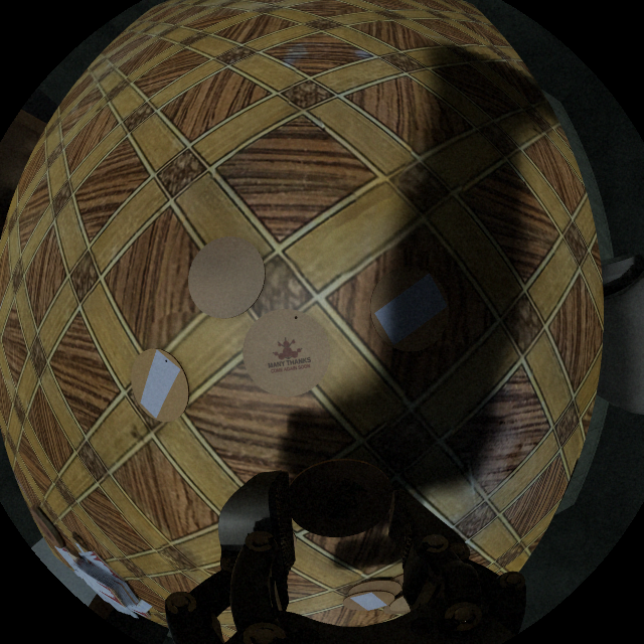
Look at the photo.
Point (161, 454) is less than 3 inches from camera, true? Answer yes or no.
no
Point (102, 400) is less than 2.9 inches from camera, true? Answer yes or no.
no
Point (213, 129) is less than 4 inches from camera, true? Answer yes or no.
no
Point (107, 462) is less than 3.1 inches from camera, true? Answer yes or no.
no
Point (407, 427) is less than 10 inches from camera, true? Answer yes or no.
yes
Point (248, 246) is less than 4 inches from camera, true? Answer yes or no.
no
